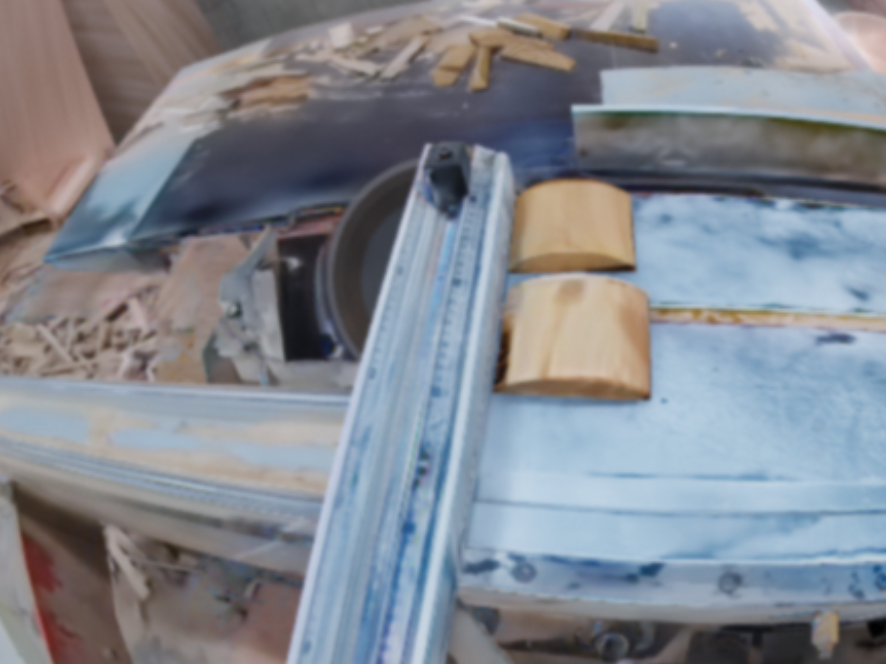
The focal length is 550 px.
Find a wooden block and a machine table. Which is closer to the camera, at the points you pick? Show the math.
Wooden block: pixel (572, 216), depth ~ 49.6 cm
Machine table: pixel (761, 488), depth ~ 35.8 cm
Comparison: 35.8 < 49.6
Answer: machine table
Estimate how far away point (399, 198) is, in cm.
61.1
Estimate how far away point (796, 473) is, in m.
0.354
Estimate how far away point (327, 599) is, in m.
0.329
